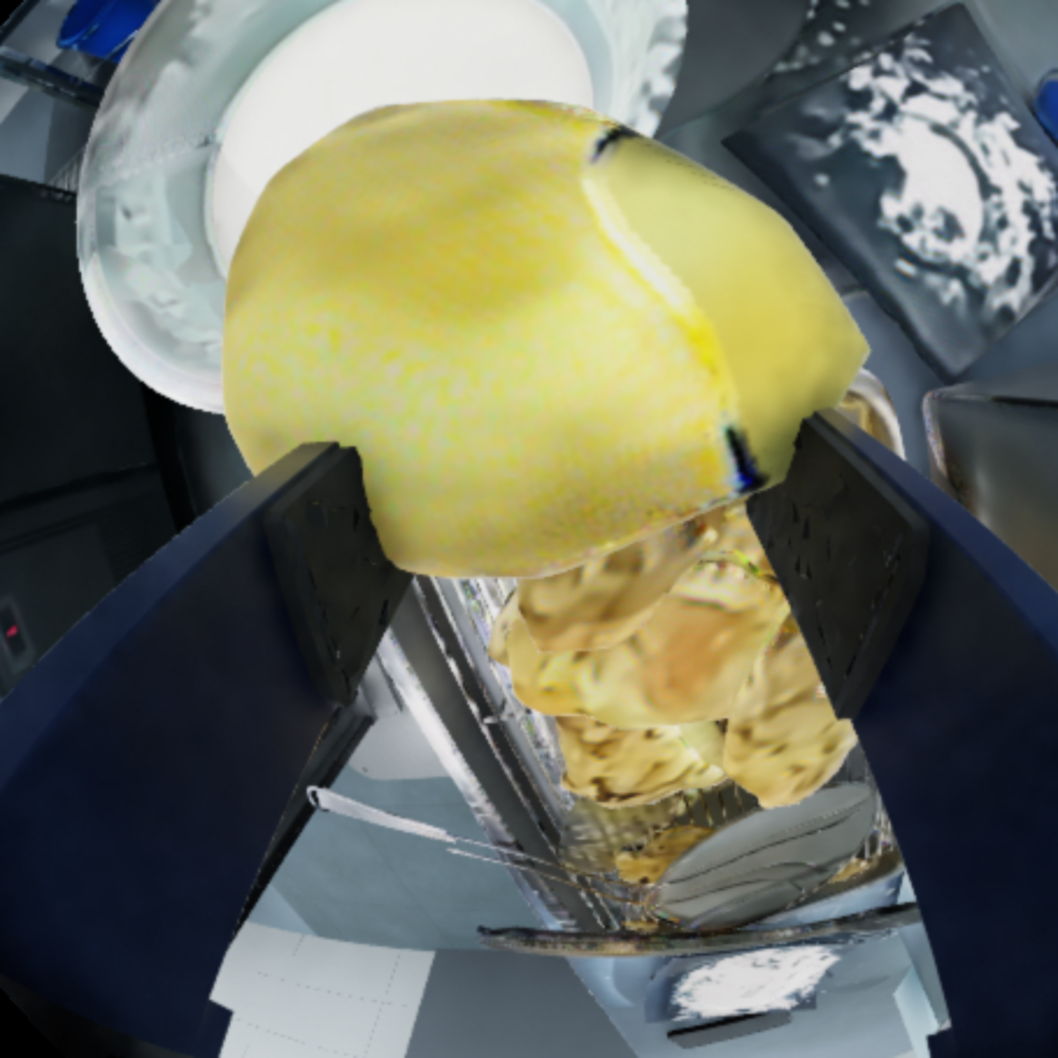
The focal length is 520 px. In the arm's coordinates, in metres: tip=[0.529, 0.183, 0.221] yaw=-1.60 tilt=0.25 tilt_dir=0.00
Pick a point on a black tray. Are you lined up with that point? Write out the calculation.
Black tray: pixel (903, 189)
Spot straight below the gripper: (604, 410)
Offset right in the picture ≈ 0.170 m
Offset up in the picture ≈ 0.141 m
Picture right, in the arm's axes = (cos(yaw), sin(yaw)) = (cos(-1.60), sin(-1.60)) = (-0.029, -1.000)
Picture up, in the arm's axes = (-sin(yaw), cos(yaw)) = (1.000, -0.029)
Move = offset right × picture right + offset up × picture up = 0.170 × (-0.029, -1.000) + 0.141 × (1.000, -0.029) = (0.136, -0.174) m
Target = tip + move = (0.529, 0.183) + (0.136, -0.174) = (0.665, 0.009) m
Length of the move = √(0.136² + (-0.174)²) = 0.221 m
Lined up (within 0.02 m)? 0.221 ≥ 0.02, so no
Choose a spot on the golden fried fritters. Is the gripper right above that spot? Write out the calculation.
Golden fried fritters: pixel (631, 680)
Spot straight below the gripper: (604, 410)
Offset right in the picture ≈ 0.013 m
Offset up in the picture ≈ -0.103 m
Picture right, in the arm's axes = (cos(yaw), sin(yaw)) = (cos(-1.60), sin(-1.60)) = (-0.029, -1.000)
Picture up, in the arm's axes = (-sin(yaw), cos(yaw)) = (1.000, -0.029)
Move = offset right × picture right + offset up × picture up = 0.013 × (-0.029, -1.000) + (-0.103) × (1.000, -0.029) = (-0.103, -0.010) m
Target = tip + move = (0.529, 0.183) + (-0.103, -0.010) = (0.426, 0.173) m
Length of the move = √((-0.103)² + (-0.010)²) = 0.103 m
Lined up (within 0.02 m)? 0.103 ≥ 0.02, so no
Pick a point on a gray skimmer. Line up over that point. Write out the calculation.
Gray skimmer: pixel (759, 866)
Spot straight below the gripper: (604, 410)
Offset right in the picture ≈ 0.113 m
Offset up in the picture ≈ -0.287 m
Picture right, in the arm's axes = (cos(yaw), sin(yaw)) = (cos(-1.60), sin(-1.60)) = (-0.029, -1.000)
Picture up, in the arm's axes = (-sin(yaw), cos(yaw)) = (1.000, -0.029)
Move = offset right × picture right + offset up × picture up = 0.113 × (-0.029, -1.000) + (-0.287) × (1.000, -0.029) = (-0.290, -0.105) m
Target = tip + move = (0.529, 0.183) + (-0.290, -0.105) = (0.239, 0.078) m
Length of the move = √((-0.290)² + (-0.105)²) = 0.308 m
Lined up before the move (within 0.02 m)? 0.308 ≥ 0.02, so no
